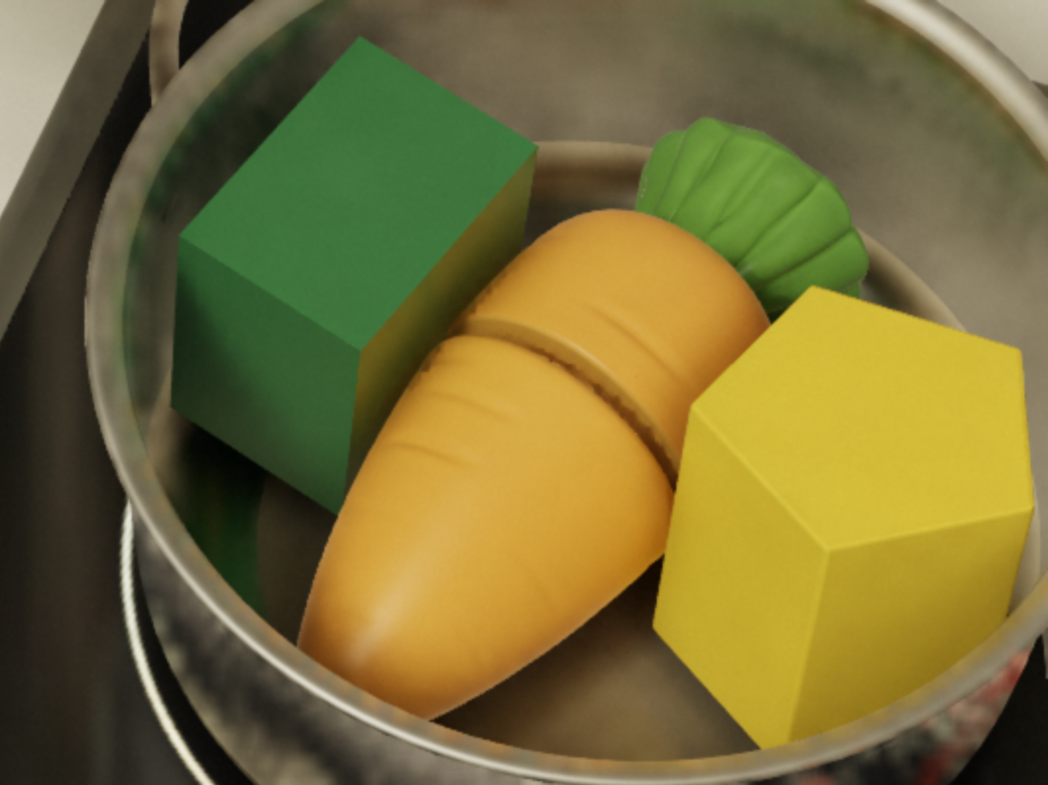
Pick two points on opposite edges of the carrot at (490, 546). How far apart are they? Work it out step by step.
Physical size ≈ 3.3 cm
Edge pixels: (359, 468), (598, 611)
Apparent size = sqrt((598 - 359)^2 + (611 - 468)^2) = 279 px
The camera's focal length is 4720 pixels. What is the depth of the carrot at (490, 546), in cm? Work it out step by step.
Depth = focal length * physical size / apparent size = 4720 * 3.3 / 279 = 55.8 cm
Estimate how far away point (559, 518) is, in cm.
54.5
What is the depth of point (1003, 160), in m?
0.56
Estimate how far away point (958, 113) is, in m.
0.57
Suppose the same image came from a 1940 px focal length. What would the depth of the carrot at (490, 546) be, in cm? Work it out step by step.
Depth = focal length * physical size / apparent size = 1940 * 3.3 / 279 = 22.9 cm
